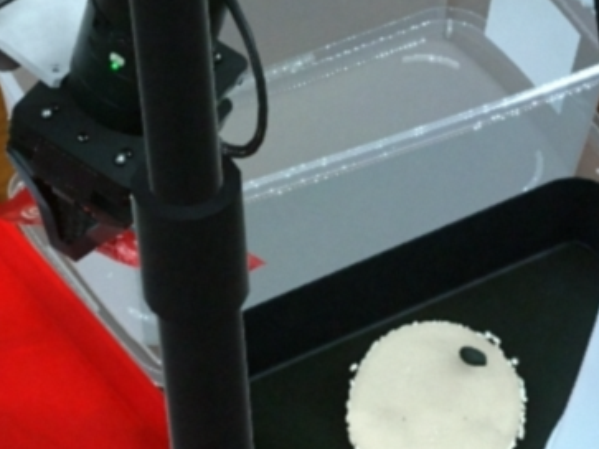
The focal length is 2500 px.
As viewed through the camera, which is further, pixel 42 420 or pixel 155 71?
pixel 42 420

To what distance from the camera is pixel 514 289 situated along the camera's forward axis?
4.436ft

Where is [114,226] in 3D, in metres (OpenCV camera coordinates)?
(-0.081, 0.001, 1.090)

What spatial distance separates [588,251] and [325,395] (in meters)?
0.182

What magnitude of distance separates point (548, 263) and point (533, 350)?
6.9 centimetres

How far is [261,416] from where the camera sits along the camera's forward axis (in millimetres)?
1281

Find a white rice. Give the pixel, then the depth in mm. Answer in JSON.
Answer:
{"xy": [423, 370], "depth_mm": 1280}

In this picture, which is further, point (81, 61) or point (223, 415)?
point (81, 61)

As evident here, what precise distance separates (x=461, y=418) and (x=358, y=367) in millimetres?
70

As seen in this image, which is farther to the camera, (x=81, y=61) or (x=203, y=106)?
(x=81, y=61)

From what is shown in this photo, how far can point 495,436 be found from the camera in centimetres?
125.8

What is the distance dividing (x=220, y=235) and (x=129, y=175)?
0.385 m

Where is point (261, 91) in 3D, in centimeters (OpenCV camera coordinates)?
(-1.5, -5.4, 102.2)

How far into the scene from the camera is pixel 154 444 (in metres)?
1.266

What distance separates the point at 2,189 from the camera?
1.414 metres

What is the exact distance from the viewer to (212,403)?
2.378 ft

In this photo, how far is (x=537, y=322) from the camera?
1.333m

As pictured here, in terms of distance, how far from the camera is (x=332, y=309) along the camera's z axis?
4.296ft
